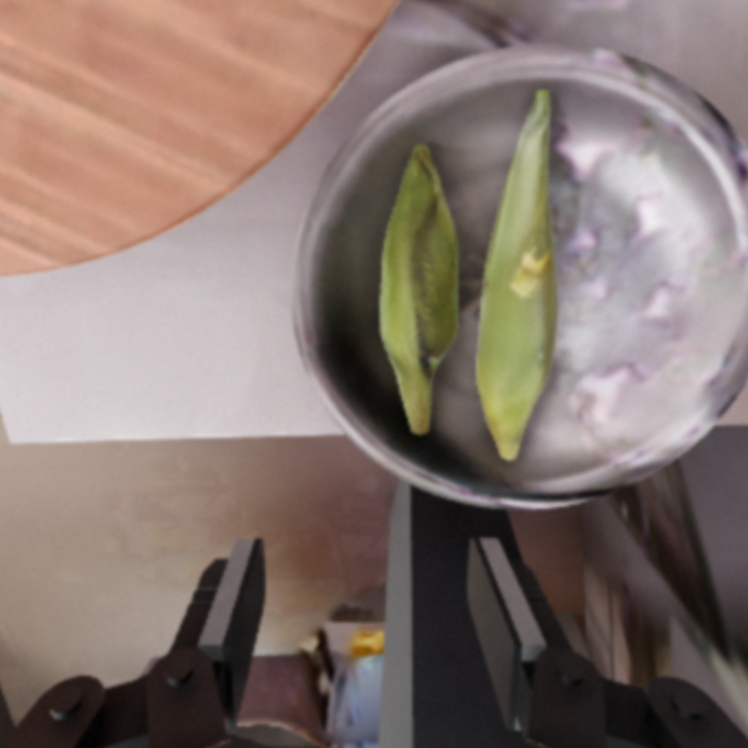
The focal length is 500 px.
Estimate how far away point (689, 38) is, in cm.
30.1
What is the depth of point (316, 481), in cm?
89.2
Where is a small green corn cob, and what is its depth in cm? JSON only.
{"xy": [422, 323], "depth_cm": 30.0}
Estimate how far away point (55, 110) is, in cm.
20.4
